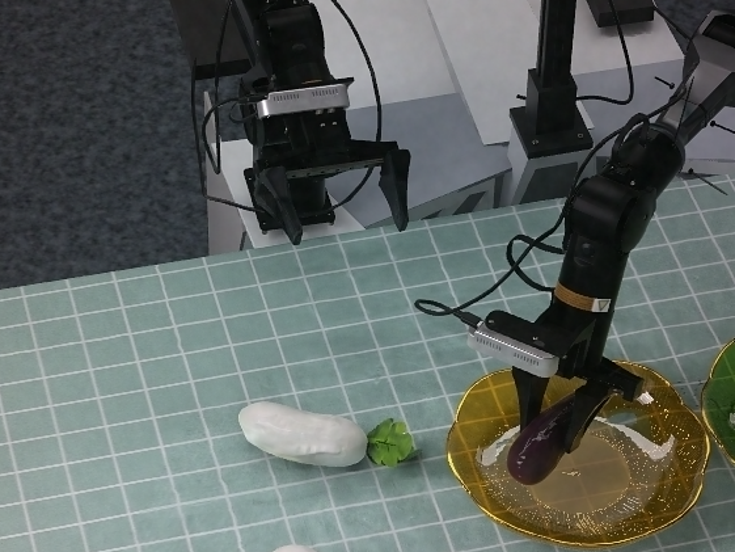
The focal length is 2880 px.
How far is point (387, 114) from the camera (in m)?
3.175
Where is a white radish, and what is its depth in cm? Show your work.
Location: (258, 428)
Endpoints: (241, 426), (421, 451)
Span in pixels = √((421 − 241)² + (451 − 426)²) = 182 px
True span ≈ 17.4 cm
Depth = focal length × true span ÷ span in pixels = 2880 × 17.4 ÷ 182 = 275.3 cm
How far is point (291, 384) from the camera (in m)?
2.840
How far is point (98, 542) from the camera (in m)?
2.695
